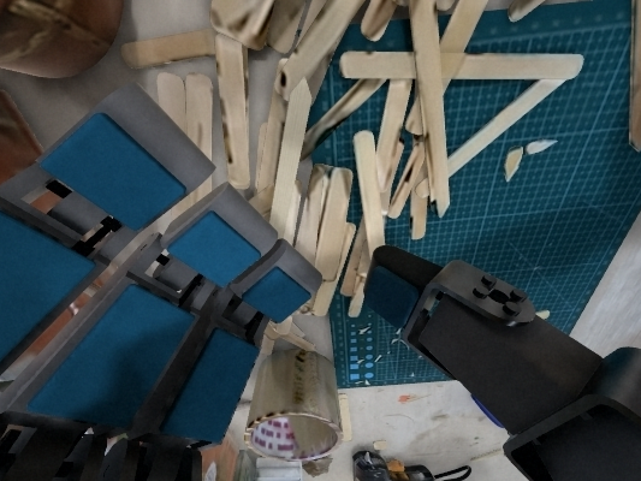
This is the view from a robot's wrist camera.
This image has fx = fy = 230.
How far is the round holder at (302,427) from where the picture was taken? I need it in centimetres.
23.6 cm
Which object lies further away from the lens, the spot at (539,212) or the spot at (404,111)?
the spot at (539,212)
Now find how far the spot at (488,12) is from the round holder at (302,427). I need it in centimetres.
33.8 cm
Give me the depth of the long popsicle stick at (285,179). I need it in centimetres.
14.1 cm
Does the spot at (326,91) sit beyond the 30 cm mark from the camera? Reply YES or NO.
NO
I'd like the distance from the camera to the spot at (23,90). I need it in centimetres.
12.2 cm
